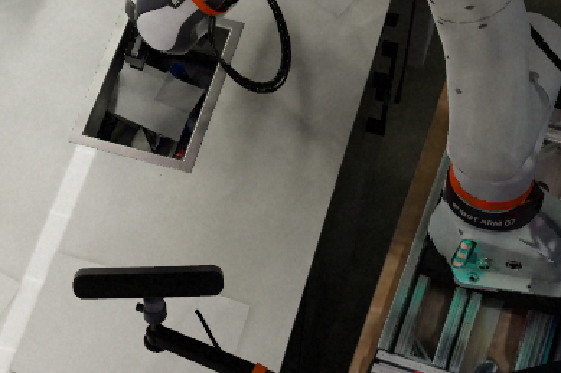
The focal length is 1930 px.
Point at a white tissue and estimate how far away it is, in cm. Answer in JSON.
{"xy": [162, 108], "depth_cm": 298.5}
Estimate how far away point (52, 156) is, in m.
2.819
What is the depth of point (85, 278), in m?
2.194
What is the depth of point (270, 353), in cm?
260.5
